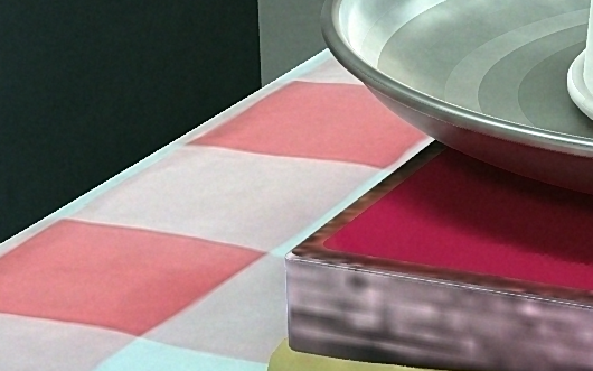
Question: How far is the spot at pixel x=360, y=179 from the spot at pixel x=229, y=90? (in cm)
Answer: 31.8 cm.

Question: how far between the spot at pixel x=339, y=93 and the spot at pixel x=534, y=165
(in cm)
Answer: 16.7 cm.

Question: What is the depth value of the spot at pixel x=339, y=93? (in cm)
Answer: 55.0 cm.

Question: What's the depth to the spot at pixel x=60, y=317? (in cm)
Answer: 45.2 cm.

Question: How far away does the spot at pixel x=104, y=186 sit from the point where this was shot? (in cm)
Answer: 50.9 cm.

Question: what depth is the spot at pixel x=360, y=179 at
(in cm)
Answer: 50.5 cm.

Question: From this vantage point, how far off is the spot at pixel x=396, y=8? (in cm)
Answer: 45.7 cm.

Question: Which of these two is further from the camera: the spot at pixel x=229, y=90, the spot at pixel x=534, y=165?
Answer: The spot at pixel x=229, y=90.

